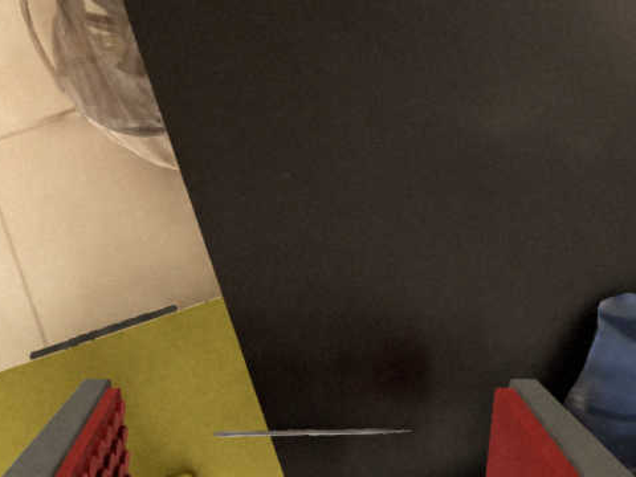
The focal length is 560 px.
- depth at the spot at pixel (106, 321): 855 mm.
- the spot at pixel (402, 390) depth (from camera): 130 mm.
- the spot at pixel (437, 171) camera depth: 130 mm.
